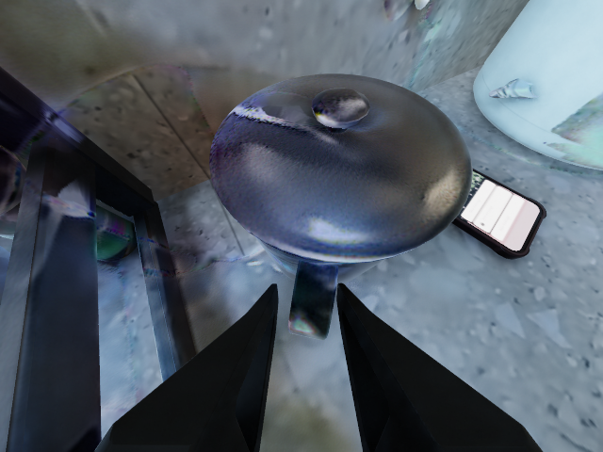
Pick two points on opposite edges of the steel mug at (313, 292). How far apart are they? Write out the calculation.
True size ≈ 3.4 cm
Opposite edges: (307, 336), (319, 260)
Size in the image = √((319 - 307)² + (336 - 260)²) = 77 px
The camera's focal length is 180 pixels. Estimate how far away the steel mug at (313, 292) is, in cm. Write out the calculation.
Depth = focal length × true size / size in the image = 180 × 3.4 / 77 = 7.9 cm
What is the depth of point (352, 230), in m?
0.06
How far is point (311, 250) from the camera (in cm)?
6.2
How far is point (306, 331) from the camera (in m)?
0.08
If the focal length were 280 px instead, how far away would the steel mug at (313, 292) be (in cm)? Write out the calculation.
Depth = focal length × true size / size in the image = 280 × 3.4 / 77 = 12.4 cm
